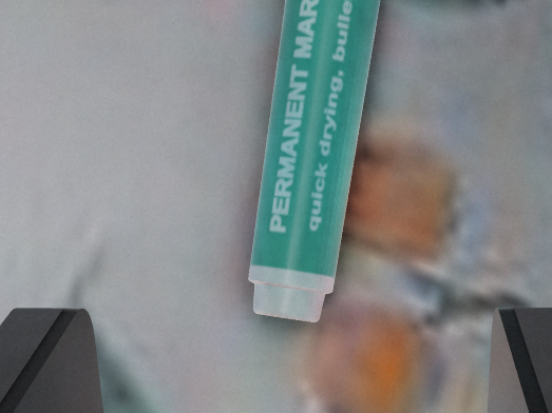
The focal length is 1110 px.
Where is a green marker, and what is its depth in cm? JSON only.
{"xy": [306, 121], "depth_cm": 18.2}
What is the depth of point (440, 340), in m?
0.199
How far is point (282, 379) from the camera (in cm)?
19.7
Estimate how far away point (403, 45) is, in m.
0.197
